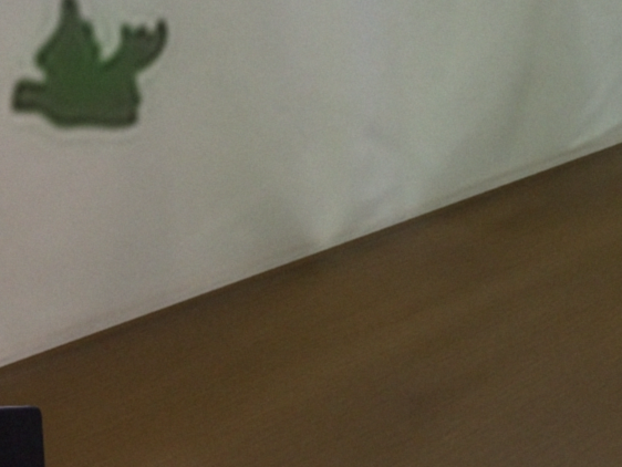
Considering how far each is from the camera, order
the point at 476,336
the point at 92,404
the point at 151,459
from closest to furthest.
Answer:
the point at 151,459
the point at 92,404
the point at 476,336

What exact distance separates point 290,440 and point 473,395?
6.5 centimetres

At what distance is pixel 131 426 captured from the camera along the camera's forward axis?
0.807 ft

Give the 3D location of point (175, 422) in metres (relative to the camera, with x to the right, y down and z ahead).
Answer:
(-0.045, 0.063, 0.247)

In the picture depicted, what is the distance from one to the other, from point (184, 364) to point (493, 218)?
0.165m

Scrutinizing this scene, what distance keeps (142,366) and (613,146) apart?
0.291m

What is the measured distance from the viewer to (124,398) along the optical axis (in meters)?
0.257

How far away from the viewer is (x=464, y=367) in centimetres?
26.2

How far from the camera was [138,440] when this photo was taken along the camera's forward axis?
0.789ft

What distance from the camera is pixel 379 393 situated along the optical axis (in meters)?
0.253

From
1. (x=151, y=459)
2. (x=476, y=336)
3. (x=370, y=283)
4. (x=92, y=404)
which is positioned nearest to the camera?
(x=151, y=459)

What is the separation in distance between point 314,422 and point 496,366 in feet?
0.228

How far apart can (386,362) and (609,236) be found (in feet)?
0.446

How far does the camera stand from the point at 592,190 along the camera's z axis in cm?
36.8

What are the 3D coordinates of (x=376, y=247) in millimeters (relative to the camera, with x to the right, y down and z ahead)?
(30, 6, 332)

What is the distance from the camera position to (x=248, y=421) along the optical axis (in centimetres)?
24.5

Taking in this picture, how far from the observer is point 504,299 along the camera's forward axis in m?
0.295

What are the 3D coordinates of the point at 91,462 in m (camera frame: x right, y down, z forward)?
(-0.069, 0.072, 0.234)

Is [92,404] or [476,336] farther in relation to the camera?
[476,336]

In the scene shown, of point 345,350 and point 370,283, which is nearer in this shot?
point 345,350

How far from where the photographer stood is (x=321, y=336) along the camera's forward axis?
11.03 inches

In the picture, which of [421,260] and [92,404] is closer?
[92,404]
